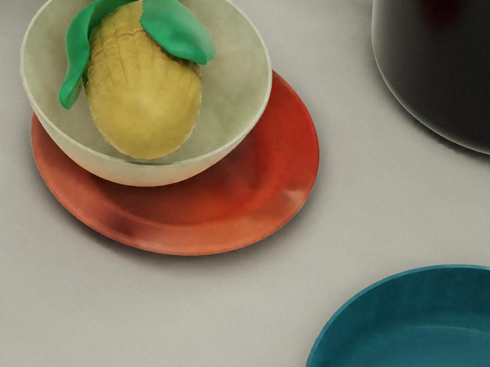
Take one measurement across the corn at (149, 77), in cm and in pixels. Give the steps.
True span ≈ 4.4 cm
Edges: (67, 68), (200, 84)
Span in pixels = √((200 - 67)² + (84 - 68)²) = 134 px
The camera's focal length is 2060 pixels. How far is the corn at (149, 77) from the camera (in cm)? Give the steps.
Distance = focal length · true span / span in pixels = 2060 · 4.4 / 134 = 67.6 cm
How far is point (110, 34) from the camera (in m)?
0.655
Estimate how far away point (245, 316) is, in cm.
66.5
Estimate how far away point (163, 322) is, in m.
0.658
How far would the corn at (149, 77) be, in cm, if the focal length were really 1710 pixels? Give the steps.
Distance = focal length · true span / span in pixels = 1710 · 4.4 / 134 = 56.1 cm
